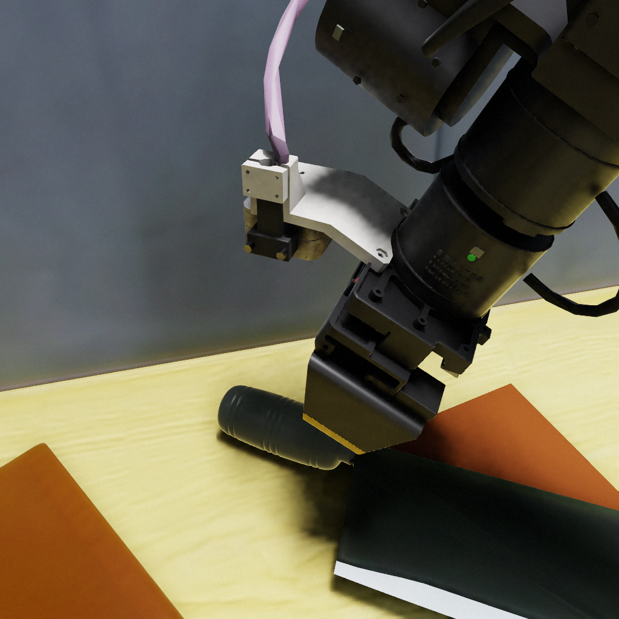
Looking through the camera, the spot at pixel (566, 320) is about 53 centimeters away.
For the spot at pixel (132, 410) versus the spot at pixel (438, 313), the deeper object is the spot at pixel (132, 410).
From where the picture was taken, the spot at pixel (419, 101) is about 24 centimeters away.
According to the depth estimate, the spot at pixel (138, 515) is 41 centimeters from the camera.
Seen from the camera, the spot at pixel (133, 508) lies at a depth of 41 centimeters.
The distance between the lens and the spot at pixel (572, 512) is 38 centimeters.
